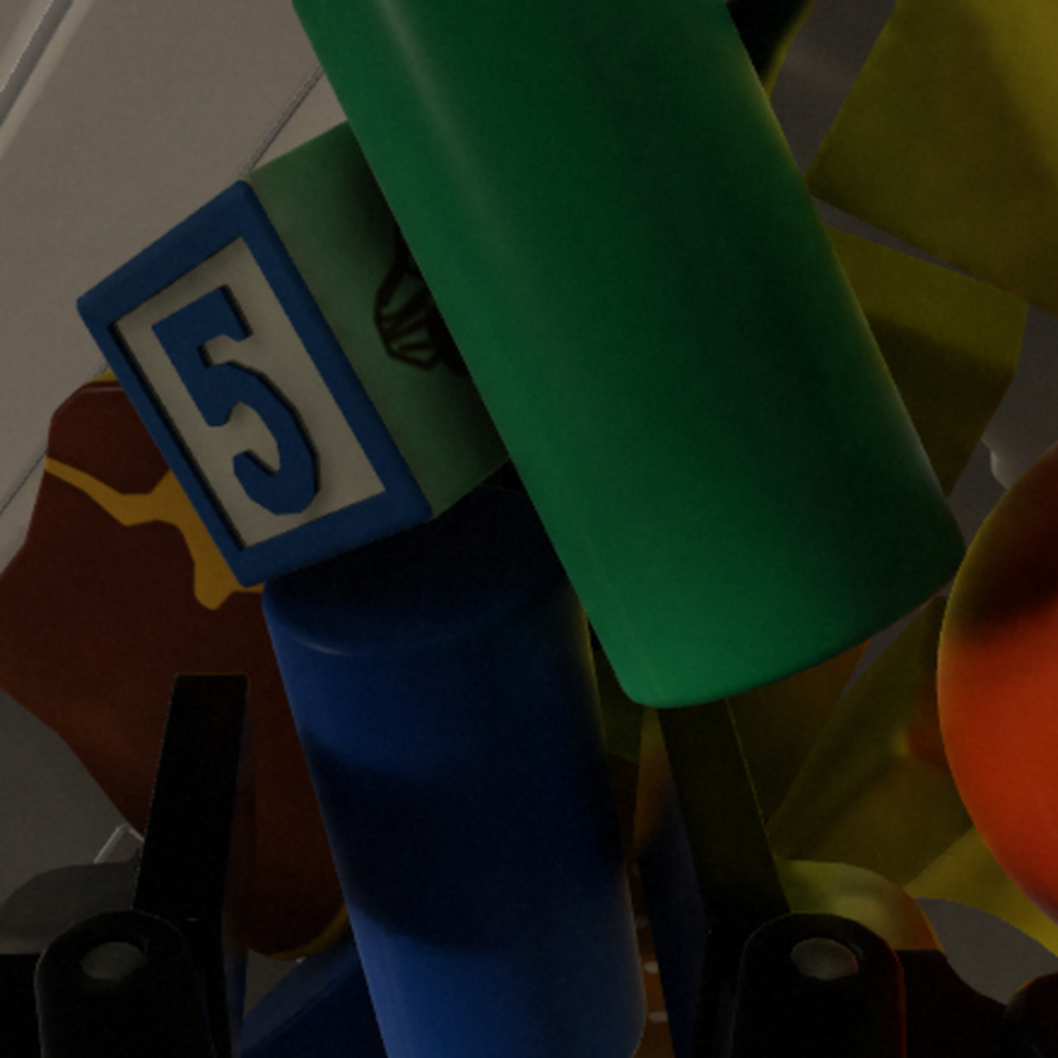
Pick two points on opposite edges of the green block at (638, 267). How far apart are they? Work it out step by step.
Physical size: about 2.7 cm
Edge pixels: (460, 354), (806, 186)
Size in the image = sqrt((806 - 460)^2 + (354 - 186)^2) = 385 px
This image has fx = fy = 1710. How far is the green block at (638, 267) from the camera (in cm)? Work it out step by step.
Depth = focal length * physical size / size in the image = 1710 * 2.7 / 385 = 12.0 cm
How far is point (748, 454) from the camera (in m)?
0.118
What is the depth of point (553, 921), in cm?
16.3
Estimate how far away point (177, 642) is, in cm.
19.8
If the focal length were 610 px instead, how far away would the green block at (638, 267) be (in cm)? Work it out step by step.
Depth = focal length * physical size / size in the image = 610 * 2.7 / 385 = 4.3 cm
